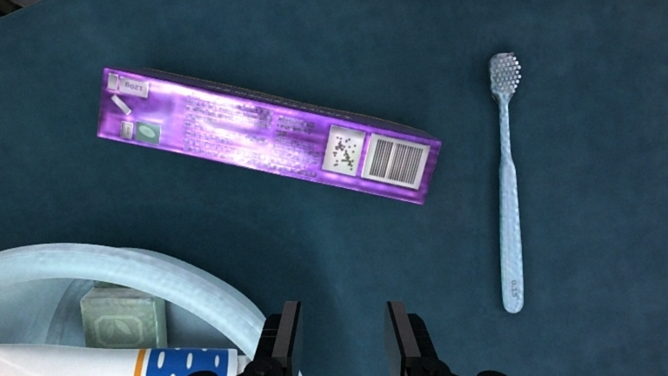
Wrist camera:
- How far does the surface at 619,27 lie from the point of view of this shot in centimeters?
- about 25.8 centimetres
- How far does the light blue toothbrush at 499,77 lie from the point of view of this shot in centimeters?
- about 25.5 centimetres
- Depth to the purple toothpaste box at 233,127, please. In centimeters, please.
- about 22.4 centimetres
